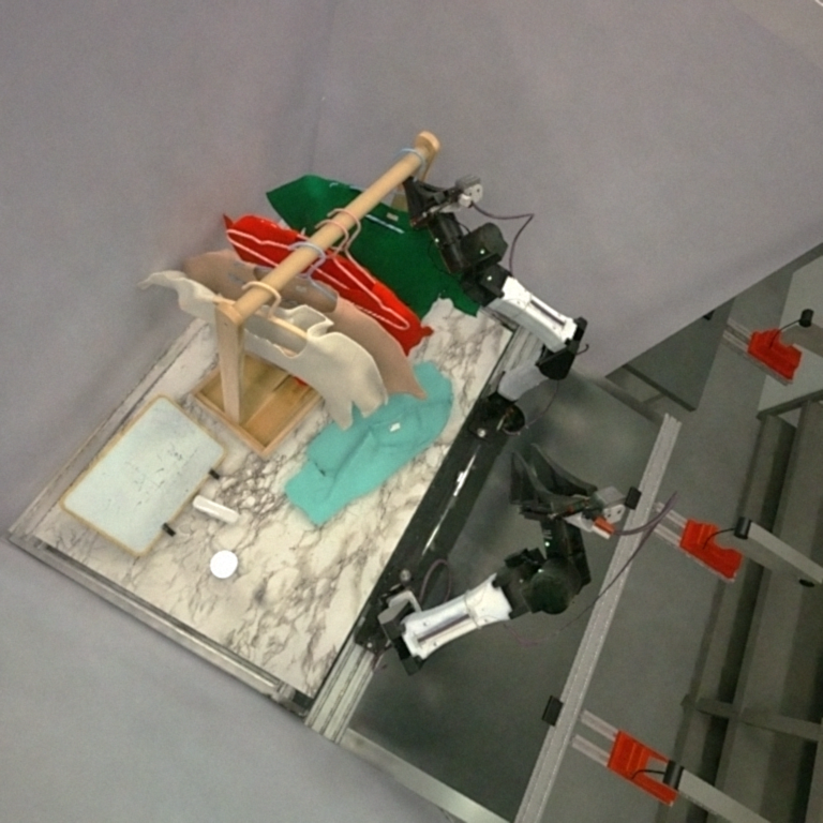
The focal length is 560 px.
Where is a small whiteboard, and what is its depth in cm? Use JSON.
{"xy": [176, 449], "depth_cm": 125.0}
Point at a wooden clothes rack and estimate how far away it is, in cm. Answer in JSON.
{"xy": [253, 392], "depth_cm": 140.7}
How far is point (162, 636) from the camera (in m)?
1.220
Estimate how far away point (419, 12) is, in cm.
108.5
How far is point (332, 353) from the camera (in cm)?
104.0
